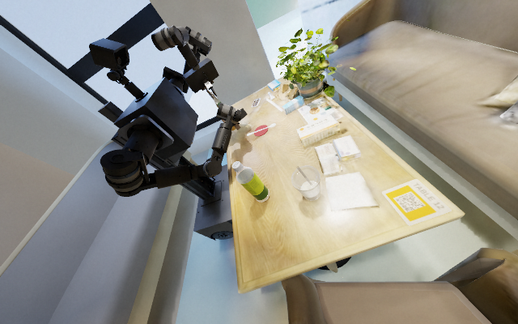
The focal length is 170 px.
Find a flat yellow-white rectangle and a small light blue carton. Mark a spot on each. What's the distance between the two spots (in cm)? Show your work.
Flat yellow-white rectangle: pixel (420, 200), depth ≈ 44.6 cm
Small light blue carton: pixel (289, 109), depth ≈ 90.7 cm
Offset in the image plane ≈ 47.3 cm
Depth offset = 90.7 - 44.6 = 46.1 cm
Distance = sqrt(offset in the image plane^2 + depth offset^2) = sqrt(47.3^2 + 46.1^2) = 66.0 cm
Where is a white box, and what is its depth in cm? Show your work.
Location: (314, 128)
Edges: (315, 121), (323, 140)
Apparent size = sqrt((323 - 315)^2 + (140 - 121)^2) = 21 px
Real size ≈ 8.7 cm
Distance = focal length * real size / apparent size = 170 * 8.7 / 21 = 70.4 cm
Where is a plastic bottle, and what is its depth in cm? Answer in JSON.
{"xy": [262, 193], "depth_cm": 61.4}
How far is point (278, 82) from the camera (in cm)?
114.6
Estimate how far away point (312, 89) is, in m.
0.870
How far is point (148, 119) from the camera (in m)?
0.631
